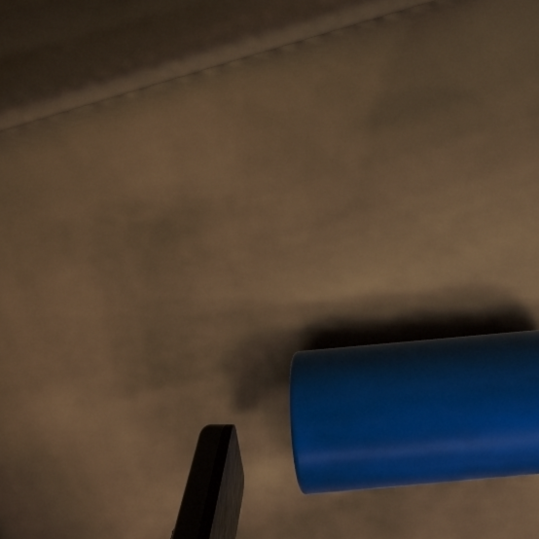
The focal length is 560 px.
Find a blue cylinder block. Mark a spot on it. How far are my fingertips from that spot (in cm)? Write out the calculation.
Where the fingertips would meet: pixel (419, 420), depth ~ 12.4 cm
Blue cylinder block: pixel (512, 395), depth ~ 10.5 cm
Ahead = object depth - fingertip depth = 10.5 - 12.4 = -1.9 cm
Right of the fingertips ~ 1.5 cm
Down from the fingertips ~ -1.0 cm
Total distance = sqrt(ahead**2 + right**2 + down**2) = sqrt((-1.9)**2 + 1.5**2 + (-1.0)**2) = 2.6 cm
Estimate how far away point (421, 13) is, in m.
0.109
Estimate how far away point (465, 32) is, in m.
0.110
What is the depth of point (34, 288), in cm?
12.3
